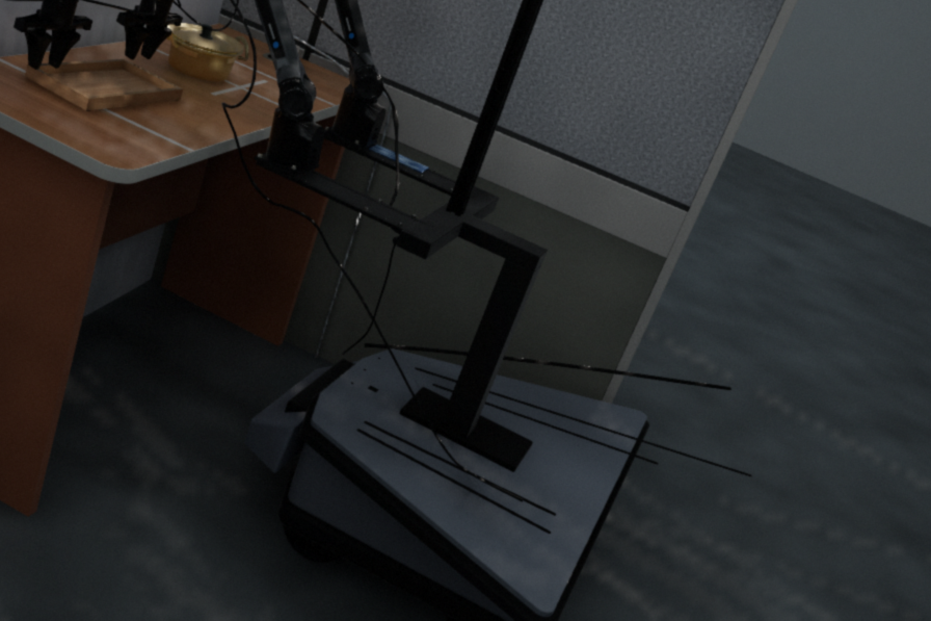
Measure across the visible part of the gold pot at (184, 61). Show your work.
Physical span ≈ 16.7 cm
Opposite edges: (168, 55), (247, 60)
Span in pixels = √((247 − 168)² + (60 − 55)²) = 79 px
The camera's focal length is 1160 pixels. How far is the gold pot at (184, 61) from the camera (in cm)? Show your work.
Depth = focal length × physical span ÷ span in pixels = 1160 × 16.7 ÷ 79 = 245.2 cm
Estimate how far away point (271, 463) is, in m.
2.290
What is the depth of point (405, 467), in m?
2.178
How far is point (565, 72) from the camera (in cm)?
268.5
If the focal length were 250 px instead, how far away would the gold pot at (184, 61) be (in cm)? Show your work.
Depth = focal length × physical span ÷ span in pixels = 250 × 16.7 ÷ 79 = 52.8 cm
